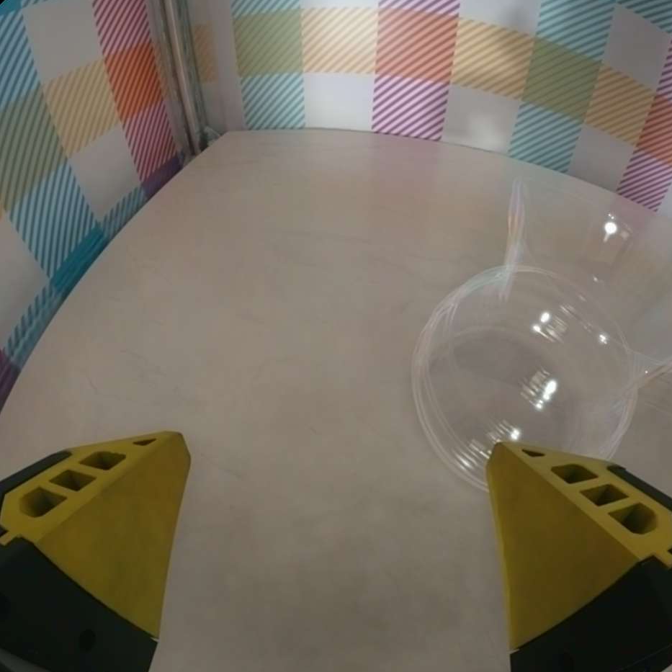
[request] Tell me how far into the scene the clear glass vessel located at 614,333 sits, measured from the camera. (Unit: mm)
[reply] 118 mm.
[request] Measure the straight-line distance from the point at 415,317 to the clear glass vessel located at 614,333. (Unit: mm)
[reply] 109 mm.
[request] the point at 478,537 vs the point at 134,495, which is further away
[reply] The point at 478,537.
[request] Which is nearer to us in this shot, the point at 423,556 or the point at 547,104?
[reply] The point at 423,556.
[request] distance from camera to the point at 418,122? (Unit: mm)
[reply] 343 mm.
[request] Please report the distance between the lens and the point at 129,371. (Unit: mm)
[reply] 168 mm.
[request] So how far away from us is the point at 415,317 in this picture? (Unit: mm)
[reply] 186 mm.
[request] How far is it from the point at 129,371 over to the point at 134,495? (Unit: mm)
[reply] 129 mm.
